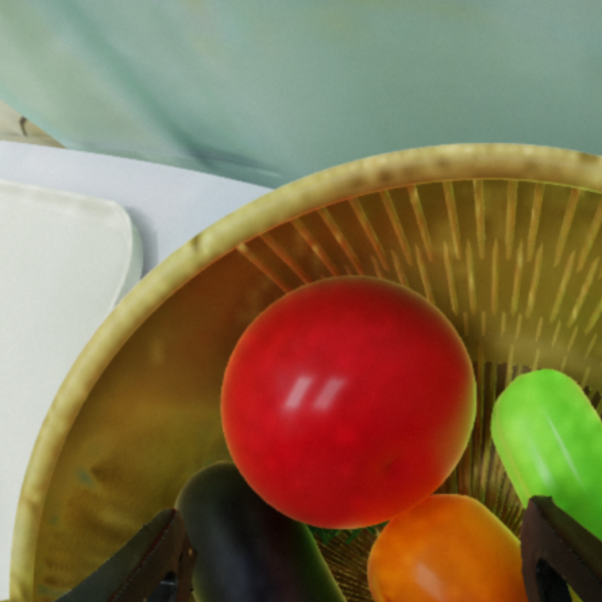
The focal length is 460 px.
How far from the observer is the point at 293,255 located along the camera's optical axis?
0.408 ft

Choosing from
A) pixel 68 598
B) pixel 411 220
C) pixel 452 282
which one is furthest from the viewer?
pixel 452 282

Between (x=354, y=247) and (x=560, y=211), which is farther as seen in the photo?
(x=354, y=247)

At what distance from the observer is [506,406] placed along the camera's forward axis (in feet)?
0.39

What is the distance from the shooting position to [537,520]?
3.12 inches

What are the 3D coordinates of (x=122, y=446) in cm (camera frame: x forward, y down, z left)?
(13.5, 4.6, 5.8)

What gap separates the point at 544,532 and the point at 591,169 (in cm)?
7.5

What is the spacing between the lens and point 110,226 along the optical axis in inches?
9.78

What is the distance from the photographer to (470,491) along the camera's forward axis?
137 millimetres

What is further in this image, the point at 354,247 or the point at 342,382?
the point at 354,247

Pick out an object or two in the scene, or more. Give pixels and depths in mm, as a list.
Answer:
- red toy tomato (367,367): 97 mm

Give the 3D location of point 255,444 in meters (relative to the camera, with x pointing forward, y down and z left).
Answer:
(0.102, 0.033, 0.011)

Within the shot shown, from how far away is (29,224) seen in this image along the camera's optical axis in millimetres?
290

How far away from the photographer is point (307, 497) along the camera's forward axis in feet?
0.33

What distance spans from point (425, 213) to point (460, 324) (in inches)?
2.20

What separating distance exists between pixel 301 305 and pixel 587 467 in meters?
0.09

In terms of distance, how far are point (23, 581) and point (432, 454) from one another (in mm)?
123

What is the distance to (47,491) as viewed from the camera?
4.42 inches
